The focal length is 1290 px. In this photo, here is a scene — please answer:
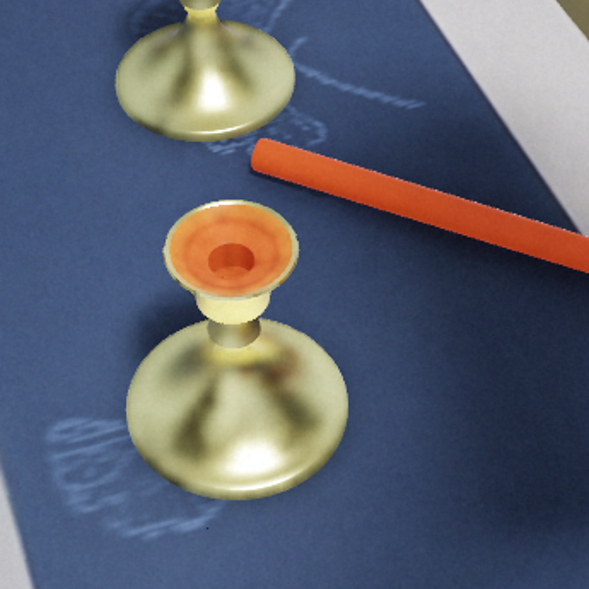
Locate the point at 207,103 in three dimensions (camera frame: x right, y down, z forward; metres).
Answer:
(-0.031, -0.068, 0.466)

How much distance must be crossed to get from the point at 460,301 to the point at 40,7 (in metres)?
0.216

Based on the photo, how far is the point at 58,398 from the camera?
38.9cm

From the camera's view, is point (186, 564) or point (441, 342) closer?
point (186, 564)

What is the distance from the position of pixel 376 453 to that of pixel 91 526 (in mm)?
86

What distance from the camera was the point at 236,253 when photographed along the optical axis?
1.135 feet

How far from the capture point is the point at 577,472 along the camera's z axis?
0.375 metres

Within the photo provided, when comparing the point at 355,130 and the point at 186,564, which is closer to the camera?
the point at 186,564

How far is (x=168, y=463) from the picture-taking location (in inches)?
14.53

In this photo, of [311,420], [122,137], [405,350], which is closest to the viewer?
[311,420]

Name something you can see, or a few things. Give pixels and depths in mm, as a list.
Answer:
- orange candle (415, 200): 431 mm
- brass candle holder (188, 79): 466 mm

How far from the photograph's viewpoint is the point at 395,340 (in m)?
0.406

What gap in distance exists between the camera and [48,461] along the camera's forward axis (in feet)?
1.228

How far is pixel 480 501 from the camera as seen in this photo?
0.368 m

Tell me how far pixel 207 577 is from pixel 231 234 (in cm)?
9.4

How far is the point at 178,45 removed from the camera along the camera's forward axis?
46.8cm

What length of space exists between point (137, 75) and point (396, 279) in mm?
130

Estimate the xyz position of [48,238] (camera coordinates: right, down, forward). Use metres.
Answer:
(-0.083, -0.019, 0.433)
